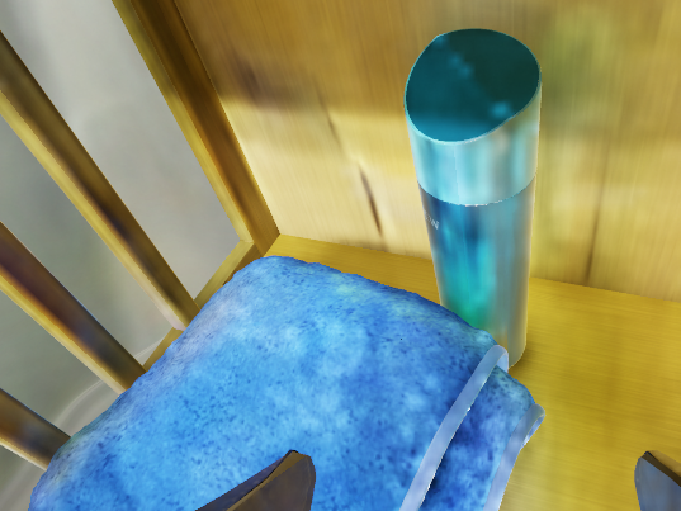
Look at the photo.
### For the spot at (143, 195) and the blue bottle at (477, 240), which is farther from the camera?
The spot at (143, 195).

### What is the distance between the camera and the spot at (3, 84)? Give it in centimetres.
25.2 cm.

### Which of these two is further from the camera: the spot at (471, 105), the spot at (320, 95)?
The spot at (320, 95).

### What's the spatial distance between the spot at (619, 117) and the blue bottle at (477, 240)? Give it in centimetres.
9.8 cm.

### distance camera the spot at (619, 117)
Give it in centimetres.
24.0 cm.

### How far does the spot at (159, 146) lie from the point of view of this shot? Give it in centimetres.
99.5 cm.

